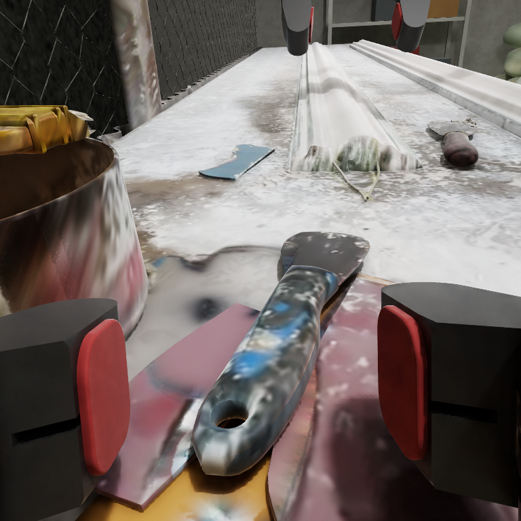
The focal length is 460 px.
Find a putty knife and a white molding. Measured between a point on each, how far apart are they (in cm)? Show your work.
Putty knife: at (290, 348), depth ≈ 16.9 cm
White molding: at (321, 123), depth ≈ 54.0 cm
Offset in the image plane ≈ 20.6 cm
Depth offset = 54.0 − 16.9 = 37.1 cm
Total distance = √(offset in the image plane² + depth offset²) = √(20.6² + 37.1²) = 42.4 cm
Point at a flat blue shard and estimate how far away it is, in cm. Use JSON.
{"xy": [241, 161], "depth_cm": 47.4}
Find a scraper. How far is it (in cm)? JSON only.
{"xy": [466, 153], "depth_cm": 41.5}
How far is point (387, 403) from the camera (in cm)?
12.3
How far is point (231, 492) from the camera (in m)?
0.14
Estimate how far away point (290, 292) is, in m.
0.21
